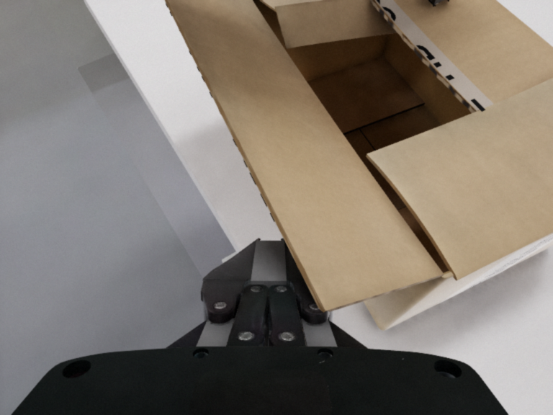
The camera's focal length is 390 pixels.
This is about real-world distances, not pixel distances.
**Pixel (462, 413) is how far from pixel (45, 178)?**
1461 mm

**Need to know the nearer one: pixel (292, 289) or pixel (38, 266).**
pixel (292, 289)

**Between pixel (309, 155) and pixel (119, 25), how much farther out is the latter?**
234 mm

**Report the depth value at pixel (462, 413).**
61 mm

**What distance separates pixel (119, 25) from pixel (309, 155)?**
336 mm

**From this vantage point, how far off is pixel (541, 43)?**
221 mm

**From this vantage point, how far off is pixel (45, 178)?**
1279 mm

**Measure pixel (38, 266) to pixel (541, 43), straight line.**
1268 mm

